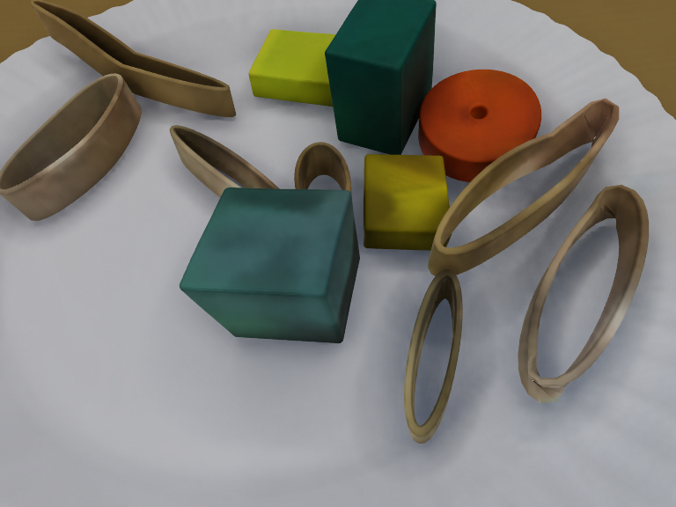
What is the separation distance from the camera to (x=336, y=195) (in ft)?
0.294

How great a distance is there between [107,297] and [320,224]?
7.0 cm

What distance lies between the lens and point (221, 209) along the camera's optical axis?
0.090 meters

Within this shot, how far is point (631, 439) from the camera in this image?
0.080 meters

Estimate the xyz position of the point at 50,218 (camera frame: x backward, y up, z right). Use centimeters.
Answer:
(-13.4, 1.1, -8.8)

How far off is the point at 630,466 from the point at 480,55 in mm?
128

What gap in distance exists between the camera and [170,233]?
12.9 cm

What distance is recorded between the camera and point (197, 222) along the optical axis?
0.131 meters

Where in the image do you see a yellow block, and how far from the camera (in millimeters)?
(393, 202), 118 millimeters

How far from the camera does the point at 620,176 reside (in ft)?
0.378

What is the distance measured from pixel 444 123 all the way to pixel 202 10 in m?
0.112

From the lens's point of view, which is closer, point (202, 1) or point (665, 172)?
point (665, 172)

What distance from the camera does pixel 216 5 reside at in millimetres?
174

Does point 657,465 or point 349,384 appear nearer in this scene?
point 657,465

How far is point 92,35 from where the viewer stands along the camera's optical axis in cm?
15.2

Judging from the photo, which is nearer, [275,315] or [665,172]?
[275,315]

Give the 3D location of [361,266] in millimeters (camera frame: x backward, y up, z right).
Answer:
(-120, -4, 6)

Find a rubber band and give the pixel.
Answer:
(628, 275)

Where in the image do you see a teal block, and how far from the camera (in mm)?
(273, 274), 80 mm

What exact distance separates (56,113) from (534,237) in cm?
15.2
